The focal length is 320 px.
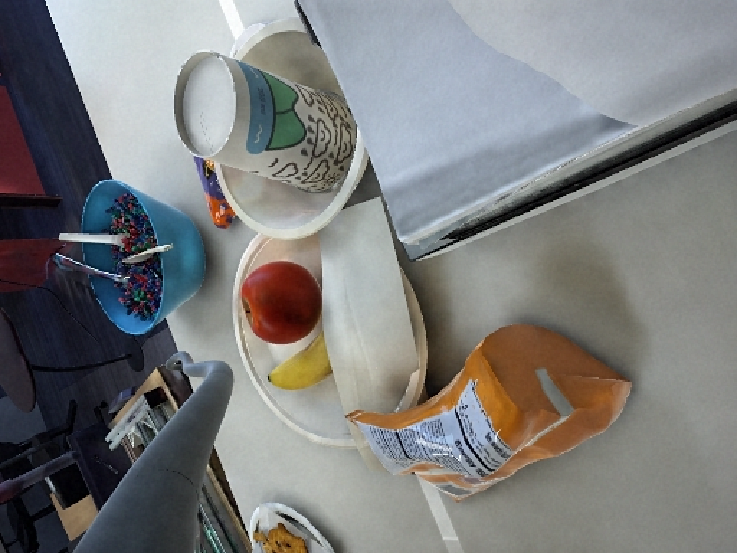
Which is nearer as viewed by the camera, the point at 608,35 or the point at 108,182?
the point at 608,35

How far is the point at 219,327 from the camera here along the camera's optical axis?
15.93 inches

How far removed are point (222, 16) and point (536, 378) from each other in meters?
0.427

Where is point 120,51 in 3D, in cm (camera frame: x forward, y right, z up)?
(41.6, -32.3, 29.3)

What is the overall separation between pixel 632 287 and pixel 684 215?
0.048m

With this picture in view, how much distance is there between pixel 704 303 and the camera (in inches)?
7.25

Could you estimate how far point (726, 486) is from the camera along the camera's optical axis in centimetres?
19.2

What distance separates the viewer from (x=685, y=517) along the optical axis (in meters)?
0.204

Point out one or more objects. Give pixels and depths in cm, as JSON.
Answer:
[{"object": "yellow banana", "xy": [298, 372], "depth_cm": 30.1}, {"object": "orange snack bag", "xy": [541, 402], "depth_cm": 16.8}, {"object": "cup", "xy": [267, 141], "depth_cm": 20.4}, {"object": "white napkin", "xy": [373, 383], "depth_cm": 26.6}, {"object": "dark grey tube", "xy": [160, 487], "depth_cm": 2.8}]

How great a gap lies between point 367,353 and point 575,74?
0.706 ft

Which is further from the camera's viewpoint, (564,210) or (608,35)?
(564,210)

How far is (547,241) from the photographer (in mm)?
217

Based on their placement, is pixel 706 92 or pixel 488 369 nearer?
pixel 706 92

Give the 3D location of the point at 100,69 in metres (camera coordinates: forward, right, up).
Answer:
(0.445, -0.373, 0.287)

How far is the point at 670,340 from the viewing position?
194 mm

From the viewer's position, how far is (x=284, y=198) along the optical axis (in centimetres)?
30.2

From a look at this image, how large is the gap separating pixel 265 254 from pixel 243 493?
1.118 feet

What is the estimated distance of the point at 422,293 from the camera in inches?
10.49
